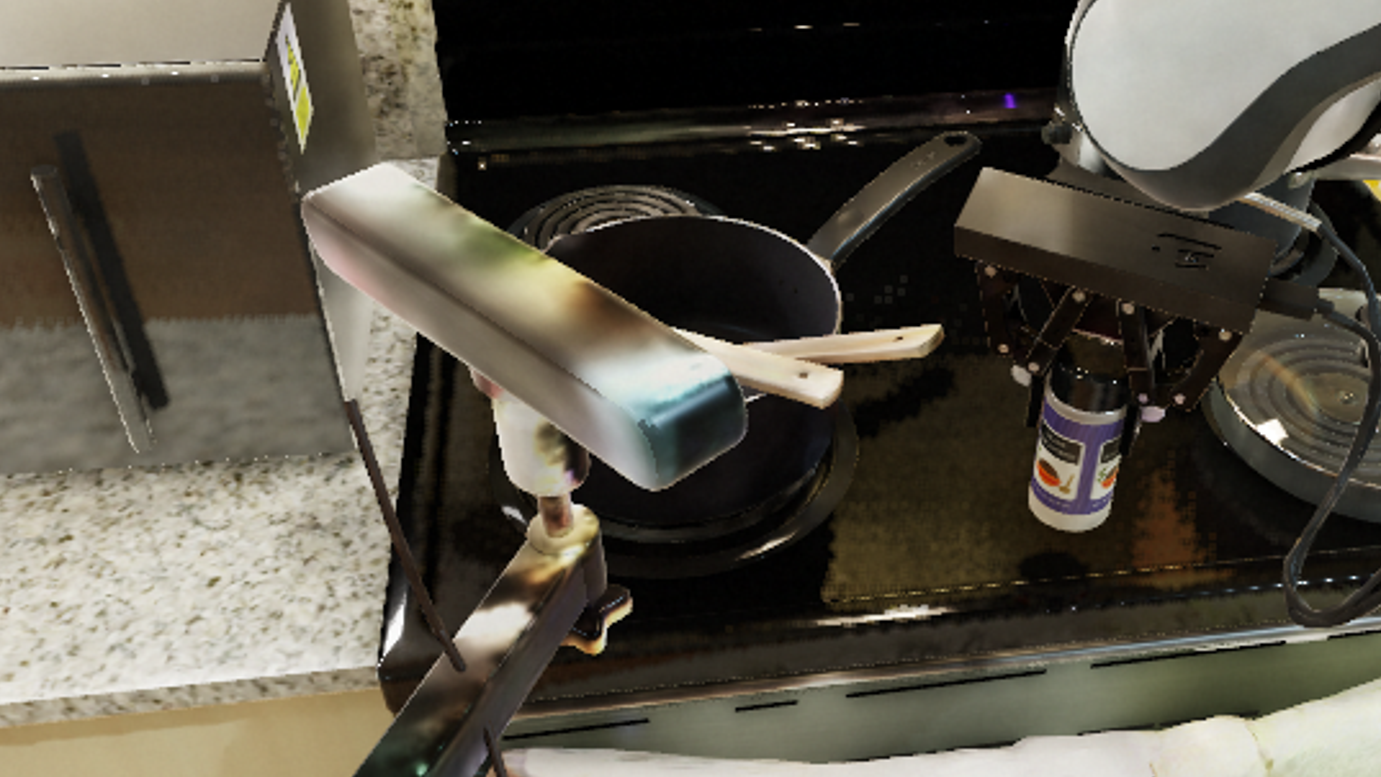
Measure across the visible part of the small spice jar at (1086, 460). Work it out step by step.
Actual span: about 4.5 cm
Opposite edges: (1036, 452), (1118, 466)
Apparent span = sqrt((1118 - 1036)^2 + (466 - 452)^2) = 83 px
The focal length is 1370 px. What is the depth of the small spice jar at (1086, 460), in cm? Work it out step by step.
Distance = focal length * actual span / apparent span = 1370 * 4.5 / 83 = 74.3 cm
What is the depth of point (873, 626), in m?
0.763
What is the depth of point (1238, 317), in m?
0.568
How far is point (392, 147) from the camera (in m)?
1.254
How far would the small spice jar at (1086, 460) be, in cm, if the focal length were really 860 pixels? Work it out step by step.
Distance = focal length * actual span / apparent span = 860 * 4.5 / 83 = 46.6 cm
